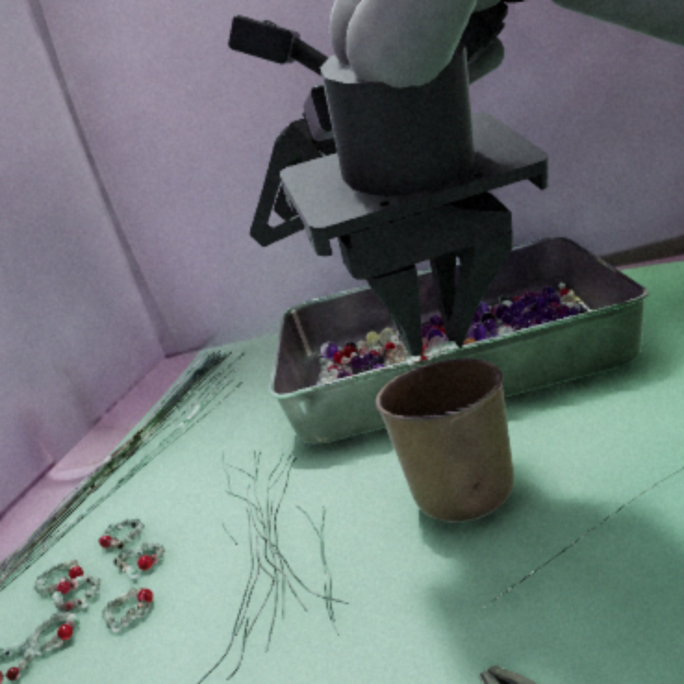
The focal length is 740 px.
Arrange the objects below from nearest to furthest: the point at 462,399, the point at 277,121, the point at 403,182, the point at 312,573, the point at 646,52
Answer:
1. the point at 403,182
2. the point at 312,573
3. the point at 462,399
4. the point at 646,52
5. the point at 277,121

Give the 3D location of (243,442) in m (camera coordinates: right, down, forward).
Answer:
(-0.070, 0.072, 0.532)

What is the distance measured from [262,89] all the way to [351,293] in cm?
19.7

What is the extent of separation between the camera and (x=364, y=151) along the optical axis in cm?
28.6

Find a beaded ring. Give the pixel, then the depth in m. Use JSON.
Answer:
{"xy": [34, 634], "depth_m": 0.378}

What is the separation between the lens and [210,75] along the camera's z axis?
66.2 cm

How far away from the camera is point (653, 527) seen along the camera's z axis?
1.083 ft

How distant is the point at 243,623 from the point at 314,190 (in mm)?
202

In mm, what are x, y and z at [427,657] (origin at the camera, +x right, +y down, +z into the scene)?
(34, 127, 297)

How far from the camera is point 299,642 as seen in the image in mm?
326

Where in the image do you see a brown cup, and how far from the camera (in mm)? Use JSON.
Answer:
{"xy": [425, 425], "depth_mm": 346}

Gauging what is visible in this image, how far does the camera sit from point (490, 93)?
0.625 metres

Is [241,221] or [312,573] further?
[241,221]

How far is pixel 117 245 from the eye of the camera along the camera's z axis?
2.395 ft

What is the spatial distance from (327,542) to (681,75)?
18.72 inches

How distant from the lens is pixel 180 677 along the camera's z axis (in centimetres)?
32.6

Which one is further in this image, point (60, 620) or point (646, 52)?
point (646, 52)

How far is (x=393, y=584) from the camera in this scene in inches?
13.52

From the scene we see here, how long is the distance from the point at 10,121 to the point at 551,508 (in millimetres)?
520
